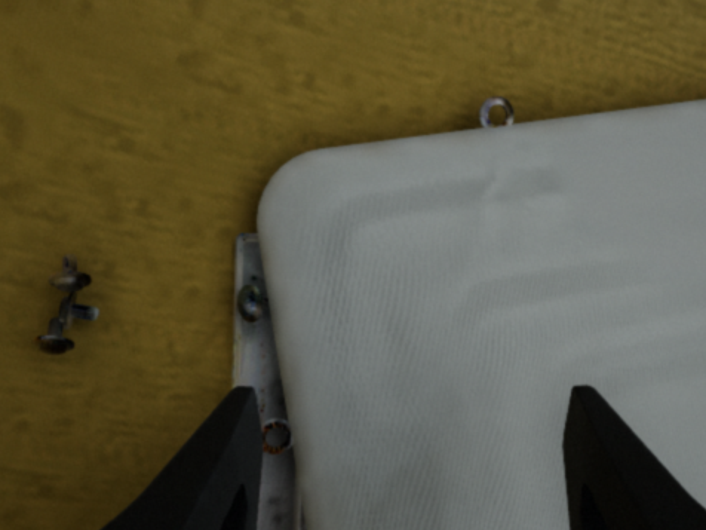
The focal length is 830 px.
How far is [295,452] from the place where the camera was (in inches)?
6.07

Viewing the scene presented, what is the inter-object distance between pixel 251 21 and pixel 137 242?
4.3 centimetres

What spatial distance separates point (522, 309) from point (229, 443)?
0.232 feet

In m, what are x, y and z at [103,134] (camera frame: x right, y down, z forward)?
(-0.042, -0.022, 0.145)

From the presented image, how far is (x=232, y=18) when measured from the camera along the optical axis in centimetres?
14.8

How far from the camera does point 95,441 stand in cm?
15.1

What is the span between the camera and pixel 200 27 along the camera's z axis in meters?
0.147

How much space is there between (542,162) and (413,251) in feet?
0.100

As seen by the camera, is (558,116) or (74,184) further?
(558,116)

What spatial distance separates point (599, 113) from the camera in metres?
0.162

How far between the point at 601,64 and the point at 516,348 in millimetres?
60

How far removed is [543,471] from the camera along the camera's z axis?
6.46 inches

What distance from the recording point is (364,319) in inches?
5.98

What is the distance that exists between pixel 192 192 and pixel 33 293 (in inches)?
1.25

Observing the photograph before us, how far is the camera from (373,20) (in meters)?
0.154

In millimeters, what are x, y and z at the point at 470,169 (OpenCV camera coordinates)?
(22, -18, 154)

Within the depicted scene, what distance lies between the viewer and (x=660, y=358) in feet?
0.550

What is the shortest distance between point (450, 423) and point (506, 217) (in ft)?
0.135

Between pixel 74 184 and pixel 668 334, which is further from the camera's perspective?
pixel 668 334

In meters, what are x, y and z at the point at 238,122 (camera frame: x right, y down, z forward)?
(-0.020, -0.025, 0.150)
